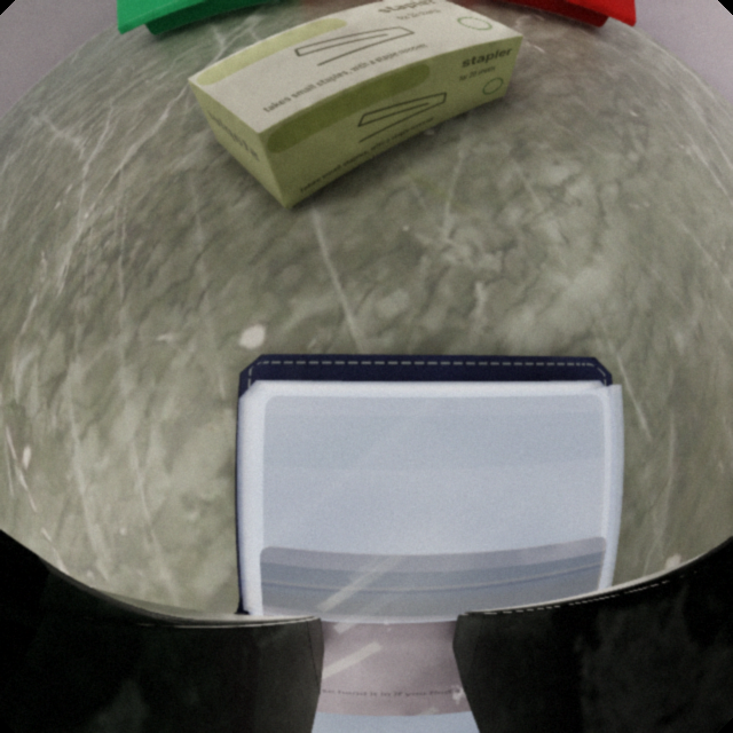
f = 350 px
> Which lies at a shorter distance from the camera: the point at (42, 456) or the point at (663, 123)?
The point at (42, 456).
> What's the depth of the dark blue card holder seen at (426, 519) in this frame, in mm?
70 millimetres.
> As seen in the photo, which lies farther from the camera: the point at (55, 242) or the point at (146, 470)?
The point at (55, 242).
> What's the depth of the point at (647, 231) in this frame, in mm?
100 millimetres.
